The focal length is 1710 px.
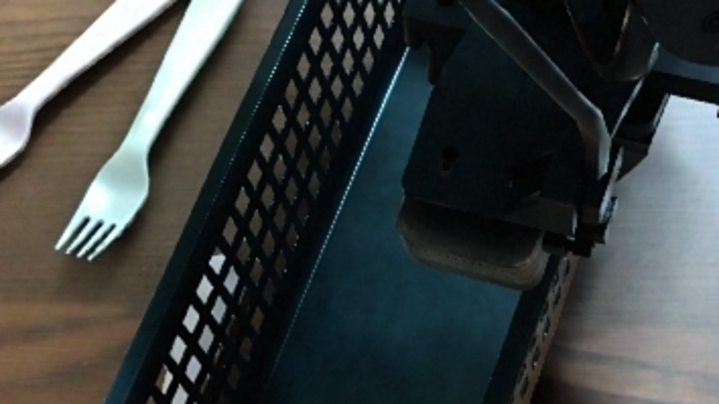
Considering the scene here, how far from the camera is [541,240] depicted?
473 millimetres

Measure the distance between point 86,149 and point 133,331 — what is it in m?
0.10

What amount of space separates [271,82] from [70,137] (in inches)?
6.31

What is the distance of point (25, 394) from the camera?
2.232 feet

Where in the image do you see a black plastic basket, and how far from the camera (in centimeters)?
(362, 386), 64.2 centimeters

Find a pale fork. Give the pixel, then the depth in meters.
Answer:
[179,63], 0.743 meters

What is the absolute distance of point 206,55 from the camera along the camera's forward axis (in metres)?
0.75

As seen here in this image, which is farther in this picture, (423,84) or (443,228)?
(423,84)

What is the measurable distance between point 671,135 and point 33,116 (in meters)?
0.27

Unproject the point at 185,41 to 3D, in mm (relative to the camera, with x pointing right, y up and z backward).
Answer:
(-76, 70, -750)

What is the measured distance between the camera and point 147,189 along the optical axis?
0.72 meters

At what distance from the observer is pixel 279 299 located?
0.65 meters

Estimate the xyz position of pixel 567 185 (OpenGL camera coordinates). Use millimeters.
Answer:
(54, 4, -443)

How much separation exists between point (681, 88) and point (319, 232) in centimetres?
22.0

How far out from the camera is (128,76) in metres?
0.76

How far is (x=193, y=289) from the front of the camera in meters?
0.59

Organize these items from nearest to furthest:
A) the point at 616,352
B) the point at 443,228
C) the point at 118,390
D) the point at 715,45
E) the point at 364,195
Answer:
the point at 715,45 → the point at 443,228 → the point at 118,390 → the point at 616,352 → the point at 364,195

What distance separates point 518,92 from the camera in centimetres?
47.9

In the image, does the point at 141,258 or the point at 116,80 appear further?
the point at 116,80
